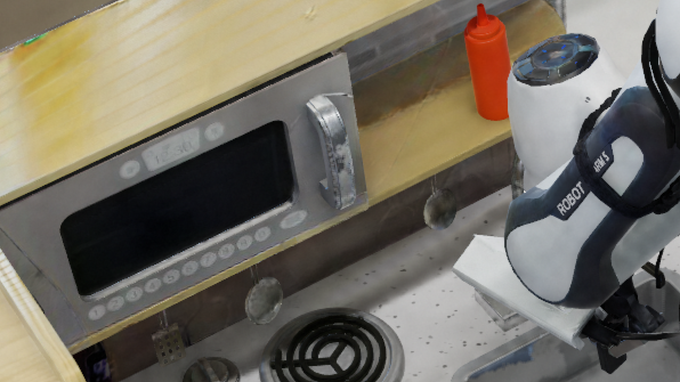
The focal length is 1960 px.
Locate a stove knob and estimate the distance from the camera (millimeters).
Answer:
[208,370], 1807 millimeters

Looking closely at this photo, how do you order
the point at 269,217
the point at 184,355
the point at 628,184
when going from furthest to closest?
1. the point at 184,355
2. the point at 269,217
3. the point at 628,184

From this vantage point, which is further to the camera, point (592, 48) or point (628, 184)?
point (592, 48)

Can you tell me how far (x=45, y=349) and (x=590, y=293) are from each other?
39.8 cm

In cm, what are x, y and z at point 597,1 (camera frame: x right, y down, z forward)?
(39.8, -29.3, 302.4)

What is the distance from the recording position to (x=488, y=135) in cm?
165.9

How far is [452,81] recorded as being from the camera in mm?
1713

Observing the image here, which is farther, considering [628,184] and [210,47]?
[210,47]

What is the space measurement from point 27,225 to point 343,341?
456 mm

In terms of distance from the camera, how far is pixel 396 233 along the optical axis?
1918 mm

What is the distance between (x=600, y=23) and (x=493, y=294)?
4.889 ft

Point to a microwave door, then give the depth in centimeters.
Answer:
(265, 169), 155.1 centimeters

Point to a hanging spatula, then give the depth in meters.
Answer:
[169, 327], 1.740 meters

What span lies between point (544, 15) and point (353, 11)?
299mm

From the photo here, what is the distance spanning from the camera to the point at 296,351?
182.8 cm

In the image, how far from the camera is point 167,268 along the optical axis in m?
1.547

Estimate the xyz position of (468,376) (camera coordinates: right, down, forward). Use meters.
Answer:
(0.117, 0.170, 1.789)

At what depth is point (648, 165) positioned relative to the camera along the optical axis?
50.09 inches

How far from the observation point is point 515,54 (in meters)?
1.729

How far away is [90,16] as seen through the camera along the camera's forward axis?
1.555 metres
